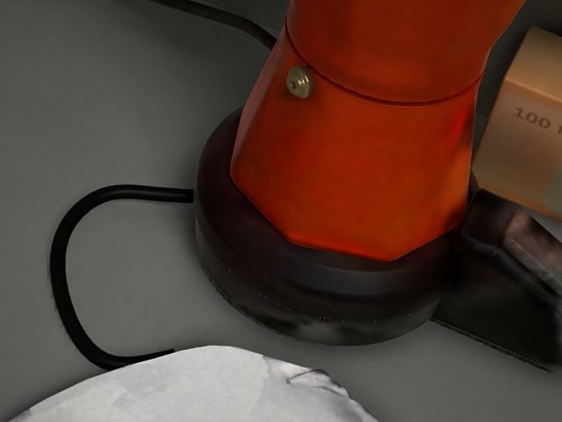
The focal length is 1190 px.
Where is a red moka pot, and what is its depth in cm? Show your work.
Pixel: (327, 178)
Endpoints: (258, 79), (472, 139)
Apparent span = √((472 − 258)² + (139 − 79)²) = 222 px
Actual span ≈ 8.7 cm
Distance = focal length × actual span ÷ apparent span = 1190 × 8.7 ÷ 222 = 46.6 cm
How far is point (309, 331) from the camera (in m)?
0.489
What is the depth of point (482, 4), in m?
0.390
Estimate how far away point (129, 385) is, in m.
0.461
